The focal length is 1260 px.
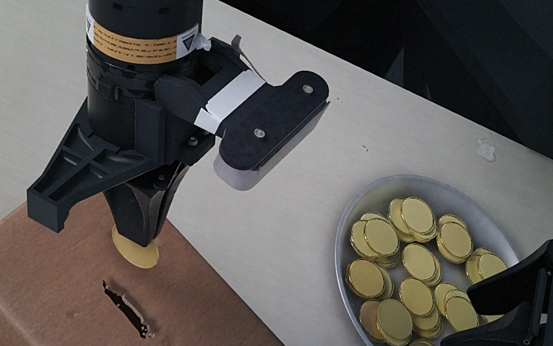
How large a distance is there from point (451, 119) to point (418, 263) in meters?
0.171

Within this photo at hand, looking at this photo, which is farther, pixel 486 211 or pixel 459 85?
pixel 459 85

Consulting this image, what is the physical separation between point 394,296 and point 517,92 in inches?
10.72

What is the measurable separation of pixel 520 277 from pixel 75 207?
309 millimetres

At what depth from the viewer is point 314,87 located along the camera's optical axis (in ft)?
2.139

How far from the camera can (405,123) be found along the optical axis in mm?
1116

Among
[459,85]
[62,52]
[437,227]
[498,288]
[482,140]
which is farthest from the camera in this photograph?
[459,85]

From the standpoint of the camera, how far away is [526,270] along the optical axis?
0.861 metres

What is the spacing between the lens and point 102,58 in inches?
24.65

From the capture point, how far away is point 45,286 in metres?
0.743

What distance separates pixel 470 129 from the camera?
1.156 metres

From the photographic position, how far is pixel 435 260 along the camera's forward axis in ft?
3.450

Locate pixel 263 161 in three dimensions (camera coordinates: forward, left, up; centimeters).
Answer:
(61.7, 0.7, 0.6)

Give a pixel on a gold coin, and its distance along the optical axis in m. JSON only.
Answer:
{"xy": [421, 305], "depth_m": 1.015}

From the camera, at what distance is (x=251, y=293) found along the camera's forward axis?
94.7 cm

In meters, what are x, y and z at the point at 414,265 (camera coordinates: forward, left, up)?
(1.034, -0.113, -0.076)

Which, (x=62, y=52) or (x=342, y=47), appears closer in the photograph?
(x=62, y=52)

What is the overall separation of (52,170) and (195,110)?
8.4cm
